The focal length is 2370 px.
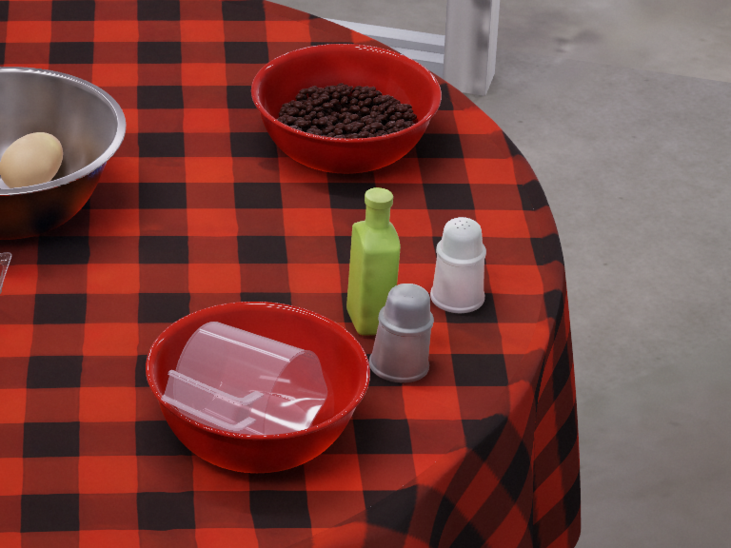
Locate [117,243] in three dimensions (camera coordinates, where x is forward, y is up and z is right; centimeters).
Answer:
(193.3, 2.5, -20.2)

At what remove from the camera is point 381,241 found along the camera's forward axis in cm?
179.5

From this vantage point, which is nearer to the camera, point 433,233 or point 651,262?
point 433,233

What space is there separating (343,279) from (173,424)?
27.1 centimetres

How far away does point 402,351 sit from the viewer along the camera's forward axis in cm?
177.6

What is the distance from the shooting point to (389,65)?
82.41 inches

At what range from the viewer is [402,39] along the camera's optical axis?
3597 millimetres

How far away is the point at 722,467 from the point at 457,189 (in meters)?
0.985

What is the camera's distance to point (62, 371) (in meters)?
1.791

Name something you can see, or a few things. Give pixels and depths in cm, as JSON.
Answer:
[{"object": "grey shaker", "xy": [401, 324], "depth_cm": 176.5}, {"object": "green bottle", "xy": [377, 251], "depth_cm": 179.4}, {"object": "red bowl", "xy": [290, 75], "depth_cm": 208.8}, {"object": "white shaker", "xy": [462, 248], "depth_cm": 183.7}]

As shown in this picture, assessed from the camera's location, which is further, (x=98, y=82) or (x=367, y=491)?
(x=98, y=82)

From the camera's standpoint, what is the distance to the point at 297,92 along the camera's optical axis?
209.4 cm

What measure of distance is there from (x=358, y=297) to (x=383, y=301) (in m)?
0.020

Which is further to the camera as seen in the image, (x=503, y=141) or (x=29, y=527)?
(x=503, y=141)

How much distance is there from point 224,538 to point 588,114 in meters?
2.000

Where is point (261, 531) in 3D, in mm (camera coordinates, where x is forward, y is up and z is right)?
(1649, -179, -73)

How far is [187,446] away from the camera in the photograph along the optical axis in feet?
5.539

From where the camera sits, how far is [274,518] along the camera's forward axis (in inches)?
65.41
